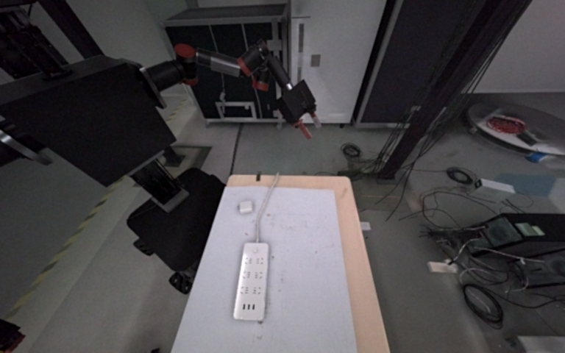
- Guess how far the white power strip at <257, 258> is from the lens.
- 593 mm
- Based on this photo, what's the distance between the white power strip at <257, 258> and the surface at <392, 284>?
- 1004 mm
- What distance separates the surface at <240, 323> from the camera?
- 511 mm
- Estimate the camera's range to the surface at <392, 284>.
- 1088 mm
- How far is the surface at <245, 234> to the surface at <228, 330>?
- 282 mm
